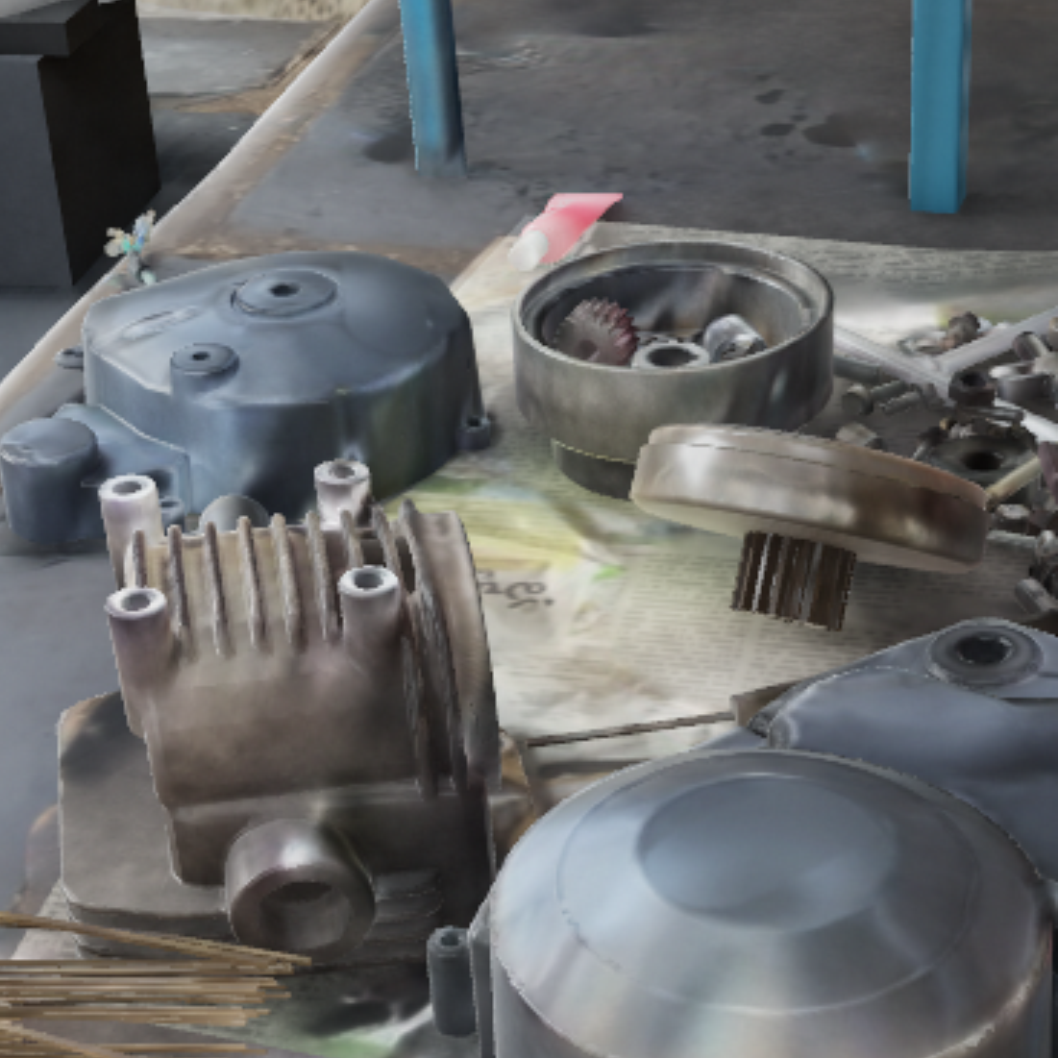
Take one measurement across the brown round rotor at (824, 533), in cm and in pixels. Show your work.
Actual size ~ 11.0 cm
Edge pixels: (631, 495), (980, 565)
Size in the image = sqrt((980 - 631)**2 + (565 - 495)**2) = 356 px
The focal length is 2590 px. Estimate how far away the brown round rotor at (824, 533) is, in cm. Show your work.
Distance = focal length * actual size / size in the image = 2590 * 11.0 / 356 = 80.0 cm
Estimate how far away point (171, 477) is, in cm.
93.0
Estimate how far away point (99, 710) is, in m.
0.791
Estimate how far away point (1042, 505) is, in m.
0.885
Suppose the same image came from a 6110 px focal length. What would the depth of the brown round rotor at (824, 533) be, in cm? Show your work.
Distance = focal length * actual size / size in the image = 6110 * 11.0 / 356 = 188.8 cm
